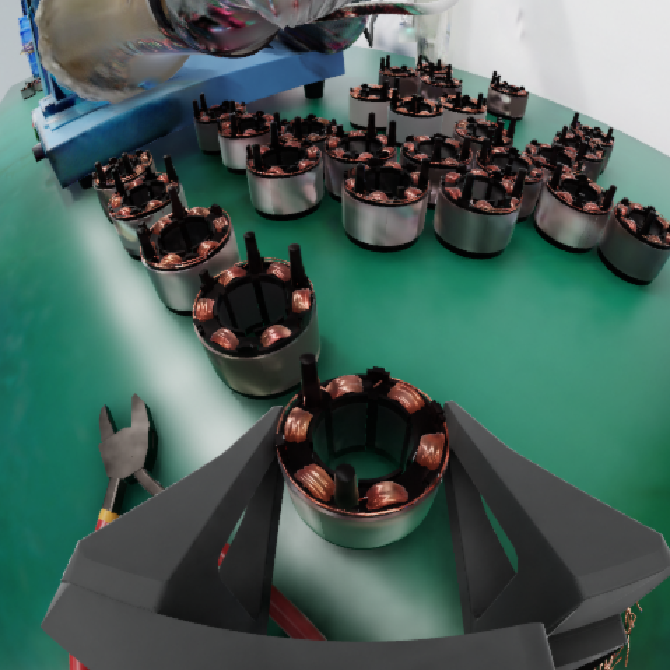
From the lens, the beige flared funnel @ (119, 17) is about 17.4 cm away.
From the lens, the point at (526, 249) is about 21.2 cm away.
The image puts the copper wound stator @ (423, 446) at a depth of 9.9 cm.
